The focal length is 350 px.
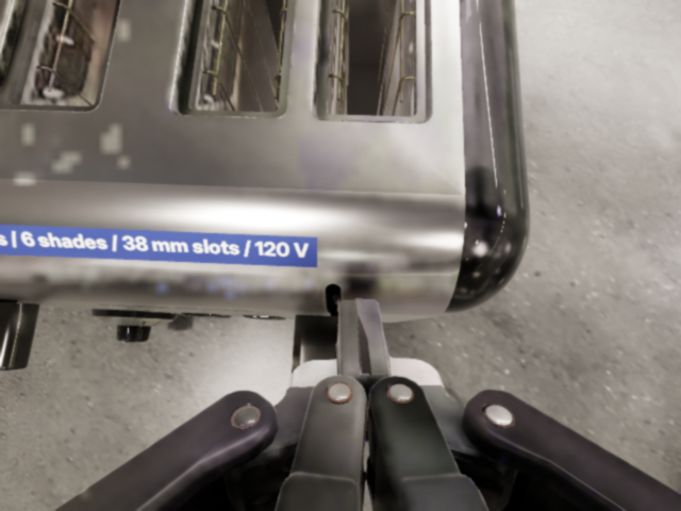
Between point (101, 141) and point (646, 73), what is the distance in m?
0.45

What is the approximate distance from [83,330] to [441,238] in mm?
308

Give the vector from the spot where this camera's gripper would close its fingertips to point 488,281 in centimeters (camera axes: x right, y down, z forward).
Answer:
(4.5, -1.5, 0.1)

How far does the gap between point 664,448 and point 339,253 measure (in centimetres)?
32.4

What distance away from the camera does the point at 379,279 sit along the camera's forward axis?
11.9 cm

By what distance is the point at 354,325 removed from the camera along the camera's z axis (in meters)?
0.10

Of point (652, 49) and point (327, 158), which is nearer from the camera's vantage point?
point (327, 158)

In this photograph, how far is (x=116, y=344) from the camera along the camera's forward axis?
0.946 ft

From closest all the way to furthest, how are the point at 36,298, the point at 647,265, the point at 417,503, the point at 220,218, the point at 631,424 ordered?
the point at 417,503
the point at 220,218
the point at 36,298
the point at 631,424
the point at 647,265

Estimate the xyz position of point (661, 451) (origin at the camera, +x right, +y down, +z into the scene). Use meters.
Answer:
(0.242, 0.148, 0.268)

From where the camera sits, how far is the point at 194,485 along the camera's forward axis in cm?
5.9

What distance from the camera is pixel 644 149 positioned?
318mm

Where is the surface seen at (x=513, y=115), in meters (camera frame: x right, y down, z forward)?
(0.062, -0.050, 0.128)

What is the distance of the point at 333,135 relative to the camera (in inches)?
4.64

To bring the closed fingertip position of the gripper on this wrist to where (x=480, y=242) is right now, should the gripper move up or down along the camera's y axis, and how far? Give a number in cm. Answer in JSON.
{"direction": "up", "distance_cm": 2.8}

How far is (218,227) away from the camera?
114 mm

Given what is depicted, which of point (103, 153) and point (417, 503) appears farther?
point (103, 153)

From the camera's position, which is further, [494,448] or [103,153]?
[103,153]

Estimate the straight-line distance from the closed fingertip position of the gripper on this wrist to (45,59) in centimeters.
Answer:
16.2

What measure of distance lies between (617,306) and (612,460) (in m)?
0.29

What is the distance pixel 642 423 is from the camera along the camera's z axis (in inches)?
10.71

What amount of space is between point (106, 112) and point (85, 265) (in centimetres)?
5.2

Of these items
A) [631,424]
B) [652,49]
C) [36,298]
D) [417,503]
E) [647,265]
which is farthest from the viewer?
[652,49]

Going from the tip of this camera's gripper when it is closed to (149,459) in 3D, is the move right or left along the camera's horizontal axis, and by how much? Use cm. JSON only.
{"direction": "left", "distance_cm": 3.9}

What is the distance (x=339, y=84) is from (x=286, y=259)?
0.238ft

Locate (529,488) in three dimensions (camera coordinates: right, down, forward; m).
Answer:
(0.038, 0.047, 0.072)

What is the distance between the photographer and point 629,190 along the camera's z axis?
310 millimetres
